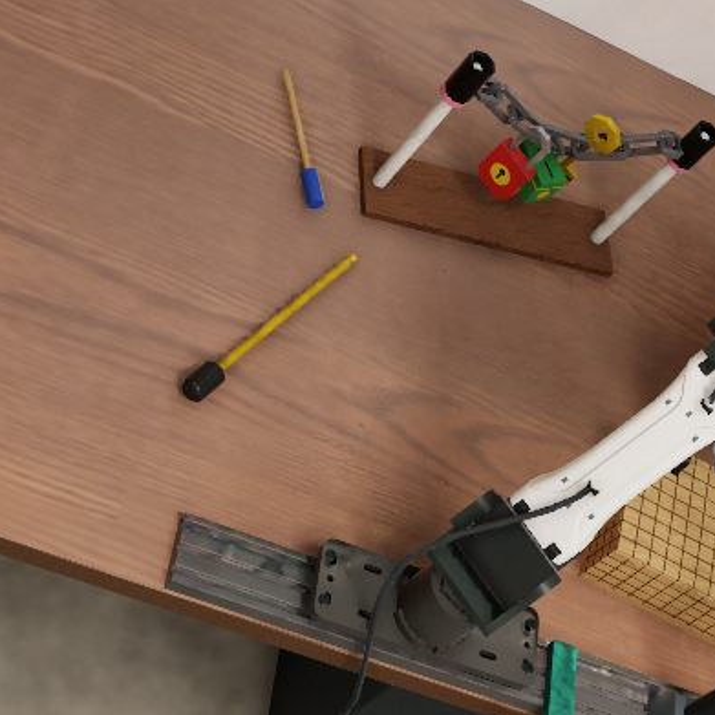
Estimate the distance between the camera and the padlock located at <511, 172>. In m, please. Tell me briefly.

1.67 m from the camera.

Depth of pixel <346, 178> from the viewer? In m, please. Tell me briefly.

1.71 m, roughly.

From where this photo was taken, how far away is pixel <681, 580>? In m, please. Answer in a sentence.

It's 1.57 m away.

